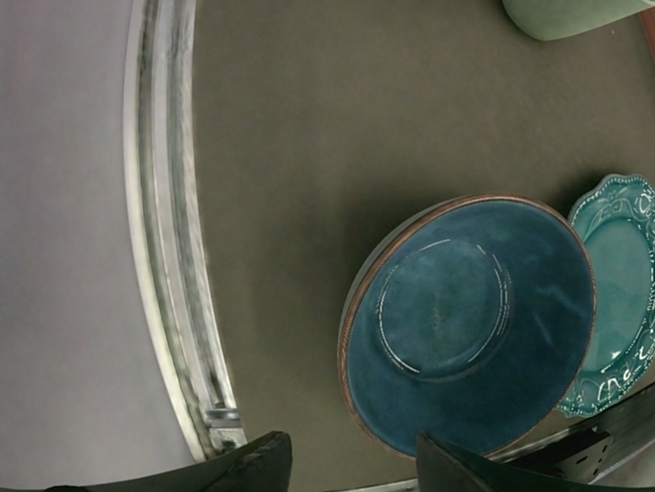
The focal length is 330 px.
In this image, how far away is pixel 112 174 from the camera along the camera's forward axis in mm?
206

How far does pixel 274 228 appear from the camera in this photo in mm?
191

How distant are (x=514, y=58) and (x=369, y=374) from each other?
0.764ft

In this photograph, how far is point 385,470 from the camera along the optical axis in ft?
0.710

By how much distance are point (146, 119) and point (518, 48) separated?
28.5cm

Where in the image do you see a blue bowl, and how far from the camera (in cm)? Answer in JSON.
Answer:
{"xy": [482, 304], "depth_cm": 19.4}

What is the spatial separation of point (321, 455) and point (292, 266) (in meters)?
0.145

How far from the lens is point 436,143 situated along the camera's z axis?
0.189 meters

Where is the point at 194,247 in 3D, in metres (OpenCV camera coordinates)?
(-0.084, 0.001, 0.197)

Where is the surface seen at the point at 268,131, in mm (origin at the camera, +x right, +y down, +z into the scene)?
(-35, -67, 184)

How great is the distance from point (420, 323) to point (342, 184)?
9.6 centimetres

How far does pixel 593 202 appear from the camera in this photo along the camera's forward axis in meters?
0.174

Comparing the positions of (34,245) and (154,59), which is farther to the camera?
(154,59)

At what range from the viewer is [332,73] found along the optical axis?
181 mm

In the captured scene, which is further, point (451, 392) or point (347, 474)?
point (347, 474)

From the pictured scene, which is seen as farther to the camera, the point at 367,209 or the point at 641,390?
the point at 641,390

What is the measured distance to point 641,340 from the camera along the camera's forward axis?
202 millimetres

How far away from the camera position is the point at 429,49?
18.1 cm
